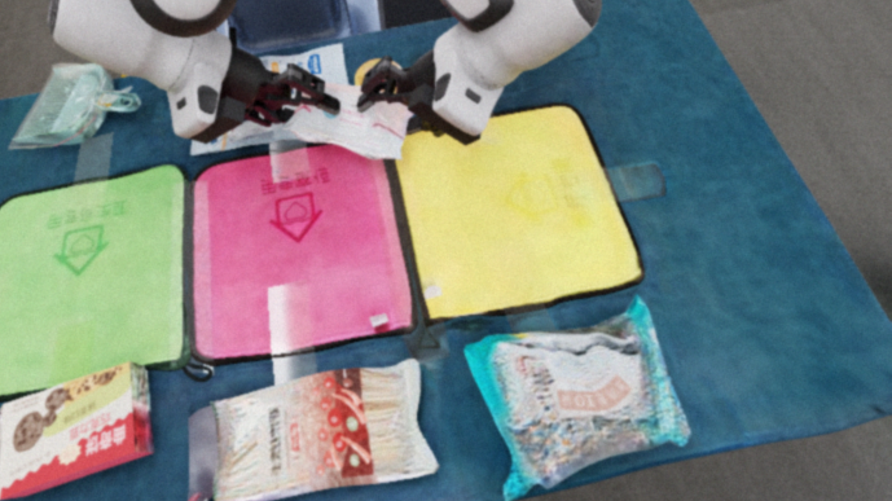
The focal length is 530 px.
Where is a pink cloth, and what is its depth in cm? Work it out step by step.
Position in the image: (316, 259)
Edge pixels: (169, 298), (379, 230)
Size in pixels = √((379 - 169)² + (298 - 230)²) = 221 px
Real size ≈ 28.9 cm
Distance = focal length · real size / size in pixels = 530 · 28.9 / 221 = 69.3 cm
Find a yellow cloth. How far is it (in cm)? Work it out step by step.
Position in the image: (531, 193)
Edge pixels: (383, 255), (665, 187)
Size in pixels = √((665 - 383)² + (255 - 187)²) = 290 px
Real size ≈ 40.2 cm
Distance = focal length · real size / size in pixels = 530 · 40.2 / 290 = 73.5 cm
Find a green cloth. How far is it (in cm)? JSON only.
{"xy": [38, 319], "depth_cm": 70.2}
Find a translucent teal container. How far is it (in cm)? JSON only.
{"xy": [78, 111], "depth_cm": 80.2}
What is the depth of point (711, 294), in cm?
66.7
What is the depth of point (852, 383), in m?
0.610
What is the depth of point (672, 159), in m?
0.759
